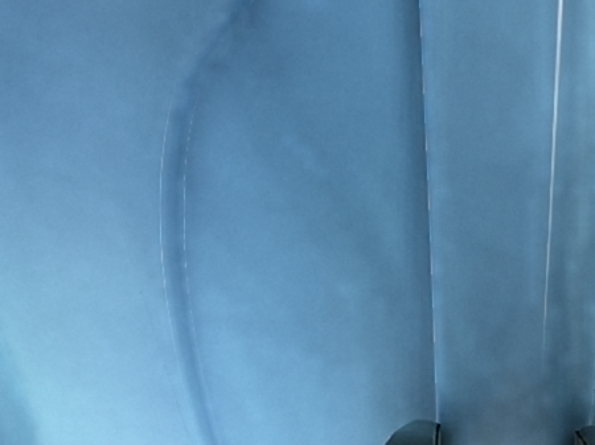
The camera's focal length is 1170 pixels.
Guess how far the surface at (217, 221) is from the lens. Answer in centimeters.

16.8 centimeters.

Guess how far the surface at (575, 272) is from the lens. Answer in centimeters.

14.7 centimeters.

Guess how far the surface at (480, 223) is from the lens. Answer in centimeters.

14.4 centimeters.

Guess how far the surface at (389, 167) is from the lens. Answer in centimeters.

15.3 centimeters.

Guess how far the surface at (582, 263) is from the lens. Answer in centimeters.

14.6 centimeters.

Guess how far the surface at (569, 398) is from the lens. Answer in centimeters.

16.3 centimeters.

